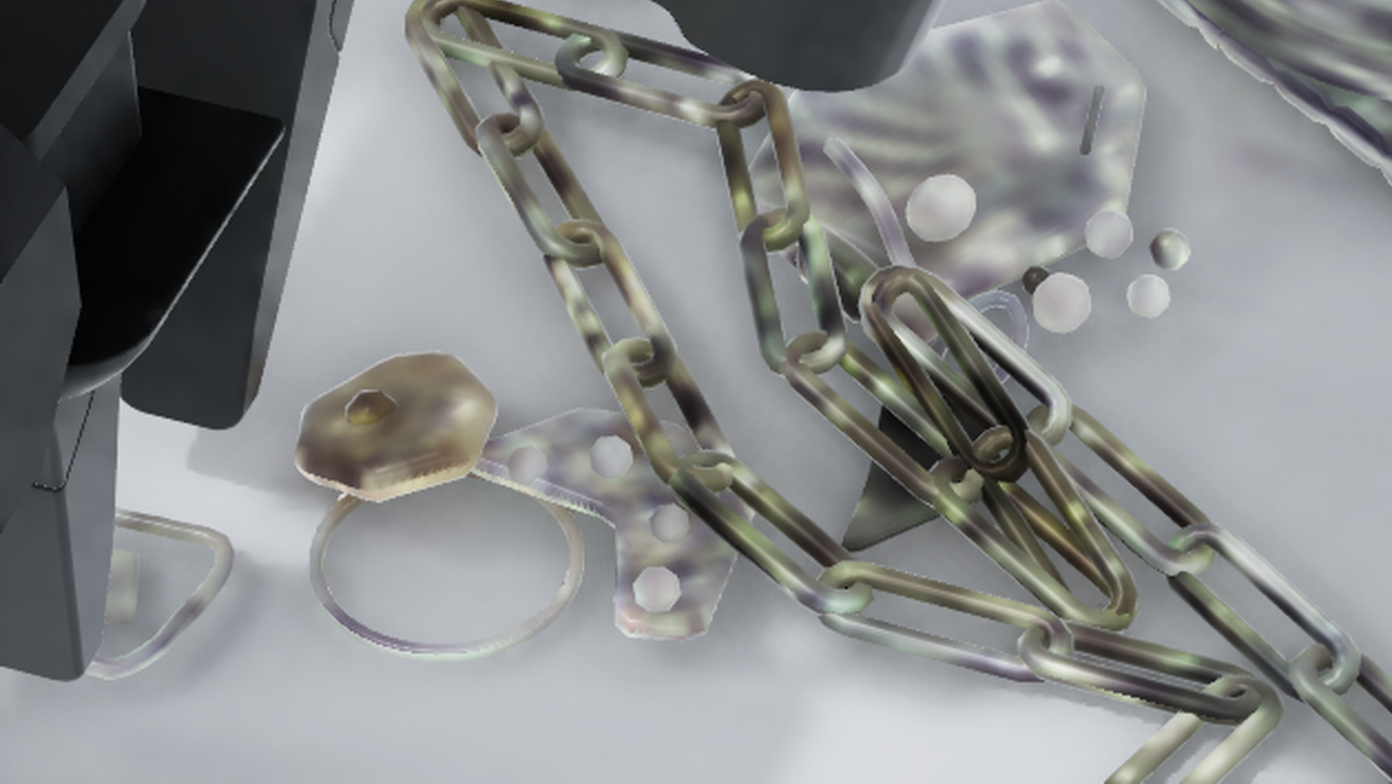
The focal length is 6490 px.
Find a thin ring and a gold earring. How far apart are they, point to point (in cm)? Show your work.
Thin ring: at (337, 519), depth: about 53.7 cm
Gold earring: at (395, 419), depth: about 53.7 cm
Difference across the image: about 0.9 cm
Depth difference = 53.7 - 53.7 = 0.0 cm
Distance = sqrt(difference across the image^2 + depth difference^2) = sqrt(0.9^2 + 0.0^2) = 0.9 cm
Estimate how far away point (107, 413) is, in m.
0.487
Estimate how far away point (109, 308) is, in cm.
44.2
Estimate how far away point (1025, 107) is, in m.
0.572
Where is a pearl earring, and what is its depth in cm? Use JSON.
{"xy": [948, 207], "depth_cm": 55.4}
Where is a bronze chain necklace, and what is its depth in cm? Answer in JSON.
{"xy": [977, 470], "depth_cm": 53.4}
